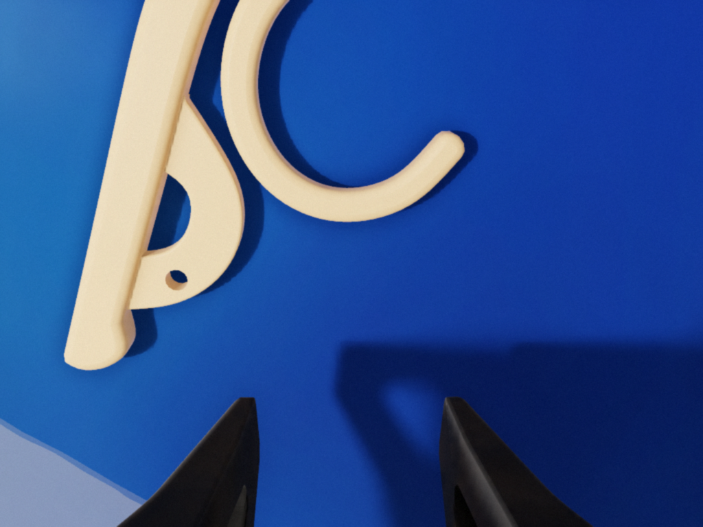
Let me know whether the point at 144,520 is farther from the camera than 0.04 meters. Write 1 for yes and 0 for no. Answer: 1
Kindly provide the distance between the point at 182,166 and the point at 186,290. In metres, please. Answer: 0.026 meters
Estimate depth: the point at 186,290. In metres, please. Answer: 0.124 meters
